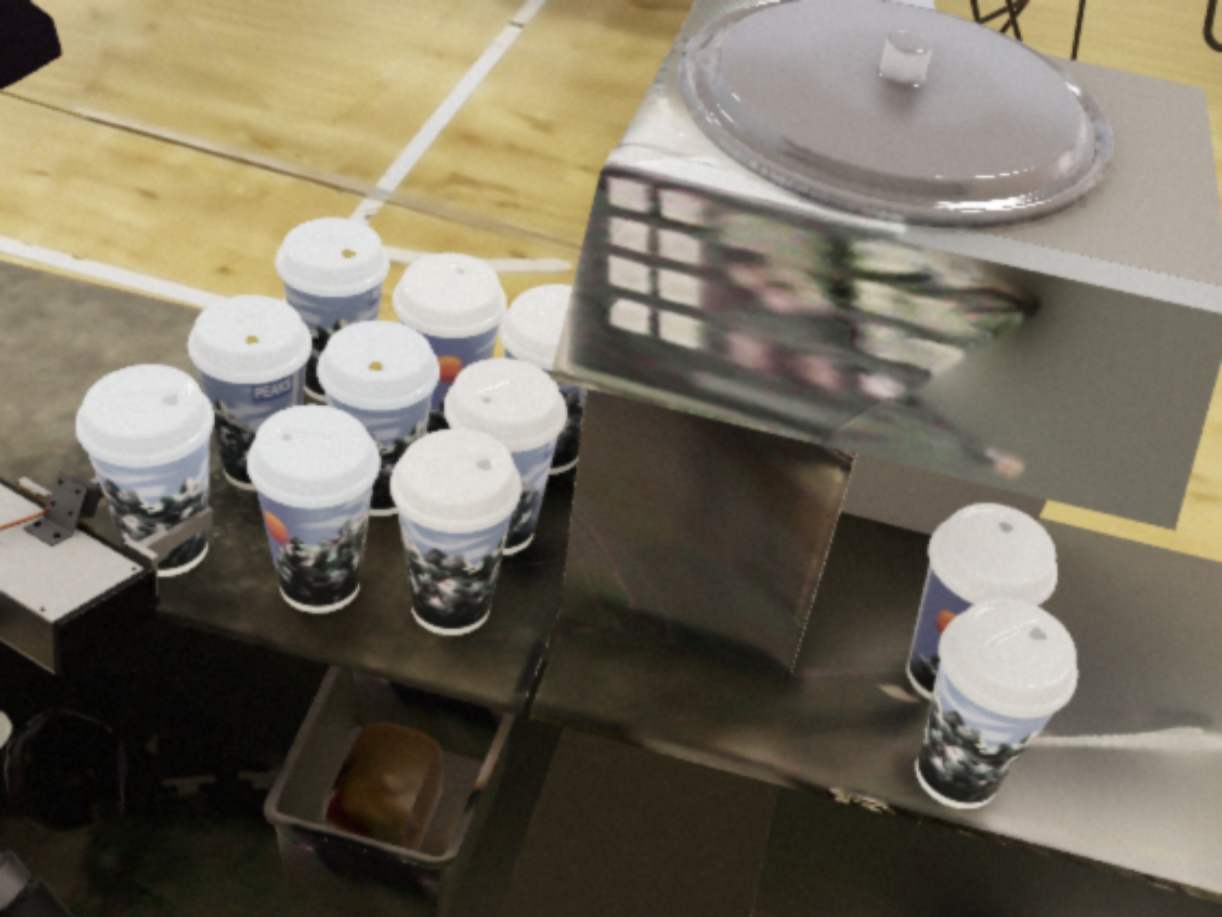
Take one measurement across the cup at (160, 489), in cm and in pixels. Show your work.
Physical size ≈ 7.0 cm
Endpoints: (106, 498), (207, 483)
Apparent size = √((207 - 106)² + (498 - 483)²) = 102 px
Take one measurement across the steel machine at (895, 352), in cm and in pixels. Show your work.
Physical size ≈ 35.8 cm
Endpoints: (576, 267), (1202, 434)
Apparent size = √((1202 - 576)² + (434 - 267)²) = 648 px
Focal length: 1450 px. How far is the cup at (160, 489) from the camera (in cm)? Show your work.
Depth = focal length · physical size / apparent size = 1450 · 7.0 / 102 = 99.5 cm
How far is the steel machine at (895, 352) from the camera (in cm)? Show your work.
Depth = focal length · physical size / apparent size = 1450 · 35.8 / 648 = 80.1 cm
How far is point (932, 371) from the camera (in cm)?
80.5
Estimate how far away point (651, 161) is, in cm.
83.3
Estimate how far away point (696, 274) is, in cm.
81.6
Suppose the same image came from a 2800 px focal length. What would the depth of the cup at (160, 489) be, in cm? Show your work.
Depth = focal length · physical size / apparent size = 2800 · 7.0 / 102 = 192.2 cm
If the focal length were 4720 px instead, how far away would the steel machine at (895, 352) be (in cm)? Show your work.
Depth = focal length · physical size / apparent size = 4720 · 35.8 / 648 = 260.8 cm
